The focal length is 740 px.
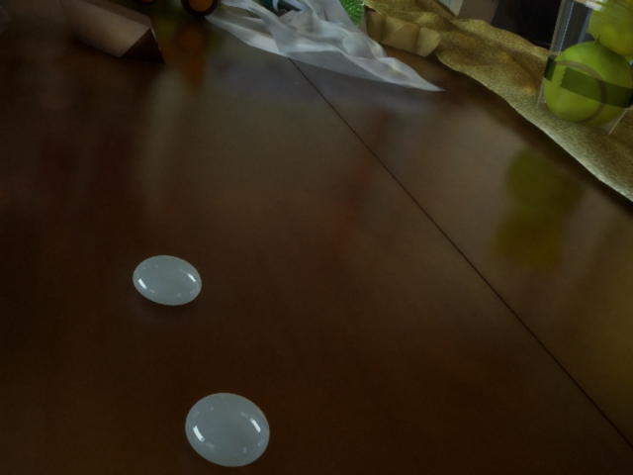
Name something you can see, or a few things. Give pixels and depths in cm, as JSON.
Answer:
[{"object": "white crumpled paper towel", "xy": [295, 37], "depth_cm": 48.7}, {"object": "tan faceted block", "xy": [376, 28], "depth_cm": 69.2}]

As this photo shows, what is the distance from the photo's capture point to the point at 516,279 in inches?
11.47

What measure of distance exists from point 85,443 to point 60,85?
229mm

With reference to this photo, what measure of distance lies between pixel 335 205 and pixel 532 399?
12.1 cm

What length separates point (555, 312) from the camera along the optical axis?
27.4 centimetres

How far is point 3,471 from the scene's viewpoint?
13.9cm

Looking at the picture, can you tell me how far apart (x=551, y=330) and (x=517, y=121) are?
1.102 feet

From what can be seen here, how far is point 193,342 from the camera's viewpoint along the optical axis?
192 mm

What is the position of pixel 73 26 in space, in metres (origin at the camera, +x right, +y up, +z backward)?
(-0.135, 0.117, -0.408)

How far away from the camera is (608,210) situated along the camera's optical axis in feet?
1.371

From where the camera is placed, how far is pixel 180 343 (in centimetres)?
19.0

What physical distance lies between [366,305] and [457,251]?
0.249 ft

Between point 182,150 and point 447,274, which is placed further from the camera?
point 182,150

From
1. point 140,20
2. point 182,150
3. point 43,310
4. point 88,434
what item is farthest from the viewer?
point 140,20

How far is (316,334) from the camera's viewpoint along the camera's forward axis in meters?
0.213

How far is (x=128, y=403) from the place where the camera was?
0.541 feet

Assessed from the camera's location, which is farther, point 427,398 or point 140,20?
point 140,20

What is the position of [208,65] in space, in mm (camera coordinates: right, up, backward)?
(-65, 104, -445)
